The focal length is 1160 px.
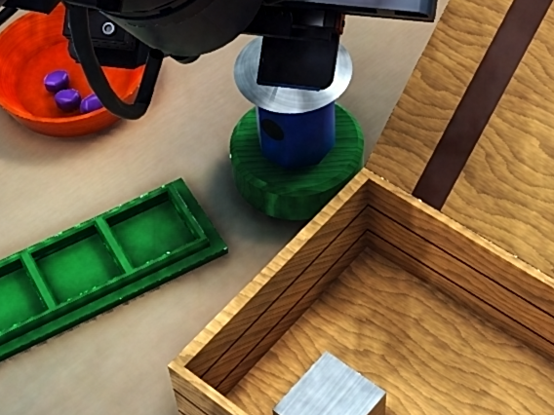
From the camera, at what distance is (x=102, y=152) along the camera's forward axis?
2.107 feet

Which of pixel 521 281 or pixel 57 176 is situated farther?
pixel 57 176

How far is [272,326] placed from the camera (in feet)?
1.77

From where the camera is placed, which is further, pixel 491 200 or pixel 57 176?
pixel 57 176

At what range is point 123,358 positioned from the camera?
1.843 feet

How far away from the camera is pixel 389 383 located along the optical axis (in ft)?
1.77

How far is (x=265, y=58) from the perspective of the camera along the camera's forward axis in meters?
0.43

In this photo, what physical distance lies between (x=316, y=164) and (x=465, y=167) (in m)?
0.10

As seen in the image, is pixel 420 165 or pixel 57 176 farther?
pixel 57 176

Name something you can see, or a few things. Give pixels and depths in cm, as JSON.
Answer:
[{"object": "tray", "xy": [98, 281], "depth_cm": 58.6}]

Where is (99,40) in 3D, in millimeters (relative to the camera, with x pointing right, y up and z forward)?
(-65, 61, 426)

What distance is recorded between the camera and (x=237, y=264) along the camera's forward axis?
1.943 ft

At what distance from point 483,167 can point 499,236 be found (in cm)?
3.2

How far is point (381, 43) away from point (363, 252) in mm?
156

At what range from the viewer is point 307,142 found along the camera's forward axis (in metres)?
0.58

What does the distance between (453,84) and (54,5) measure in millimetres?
308

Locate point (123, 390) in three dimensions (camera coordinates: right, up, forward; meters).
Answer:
(-0.073, -0.087, 0.551)

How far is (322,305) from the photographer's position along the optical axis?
566 millimetres
